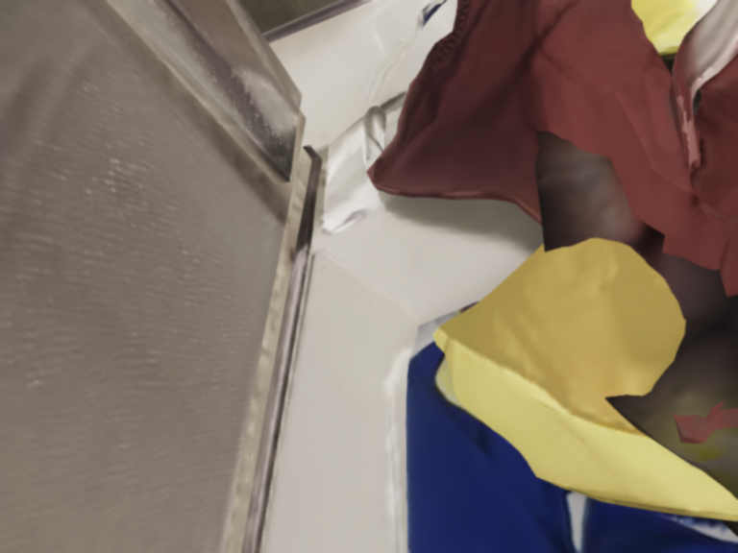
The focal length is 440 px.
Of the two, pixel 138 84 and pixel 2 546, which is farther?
pixel 138 84

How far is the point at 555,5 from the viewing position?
0.107 m

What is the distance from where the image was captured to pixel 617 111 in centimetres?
8.1

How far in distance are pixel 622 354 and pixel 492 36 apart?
0.290 ft

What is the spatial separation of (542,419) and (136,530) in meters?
0.075

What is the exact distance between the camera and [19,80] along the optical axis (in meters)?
0.070

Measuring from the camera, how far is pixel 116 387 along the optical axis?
0.260 ft

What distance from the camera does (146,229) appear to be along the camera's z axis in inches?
3.49

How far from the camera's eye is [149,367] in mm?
86

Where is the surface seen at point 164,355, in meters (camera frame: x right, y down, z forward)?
(-0.041, 0.016, 0.089)

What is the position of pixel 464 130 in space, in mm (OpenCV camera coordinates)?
(25, -38, 113)

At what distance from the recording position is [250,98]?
0.119 m

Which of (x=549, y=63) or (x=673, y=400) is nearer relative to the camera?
(x=673, y=400)

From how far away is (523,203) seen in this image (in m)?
0.094

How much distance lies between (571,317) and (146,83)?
9.7 centimetres

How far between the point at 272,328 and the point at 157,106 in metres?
0.063

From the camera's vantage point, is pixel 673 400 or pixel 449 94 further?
pixel 449 94
